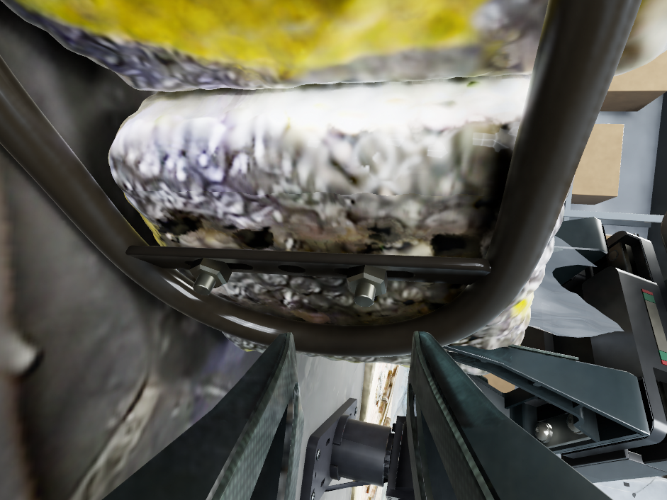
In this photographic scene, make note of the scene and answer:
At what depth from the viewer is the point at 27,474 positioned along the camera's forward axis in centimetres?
11.6

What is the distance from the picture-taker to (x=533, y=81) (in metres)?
0.07

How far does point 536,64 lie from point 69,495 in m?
0.17

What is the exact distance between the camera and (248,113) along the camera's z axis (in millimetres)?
109

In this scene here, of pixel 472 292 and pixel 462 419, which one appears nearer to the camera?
pixel 462 419

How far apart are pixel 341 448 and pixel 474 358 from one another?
0.34 metres

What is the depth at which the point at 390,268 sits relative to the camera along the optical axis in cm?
10.8

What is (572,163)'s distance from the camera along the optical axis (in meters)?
0.07

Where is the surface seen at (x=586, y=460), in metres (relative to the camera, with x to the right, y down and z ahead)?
(0.100, 0.083, 0.156)

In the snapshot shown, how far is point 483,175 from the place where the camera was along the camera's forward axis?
9.2 centimetres

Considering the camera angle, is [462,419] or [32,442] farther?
[32,442]

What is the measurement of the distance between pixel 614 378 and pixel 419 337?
92 mm

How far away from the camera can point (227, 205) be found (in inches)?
4.64

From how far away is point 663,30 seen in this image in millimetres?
81

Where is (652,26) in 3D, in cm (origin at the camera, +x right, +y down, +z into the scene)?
(6.4, -4.5, 8.0)

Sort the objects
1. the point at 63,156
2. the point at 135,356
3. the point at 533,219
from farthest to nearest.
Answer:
the point at 135,356
the point at 63,156
the point at 533,219

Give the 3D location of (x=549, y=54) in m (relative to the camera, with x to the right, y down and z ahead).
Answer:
(0.033, -0.030, 0.061)

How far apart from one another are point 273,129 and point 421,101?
0.04m

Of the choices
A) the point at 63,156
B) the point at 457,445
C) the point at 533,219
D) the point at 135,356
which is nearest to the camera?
the point at 457,445

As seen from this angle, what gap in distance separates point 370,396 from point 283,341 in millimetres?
611

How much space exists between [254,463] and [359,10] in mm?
85

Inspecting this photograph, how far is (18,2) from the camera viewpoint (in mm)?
88
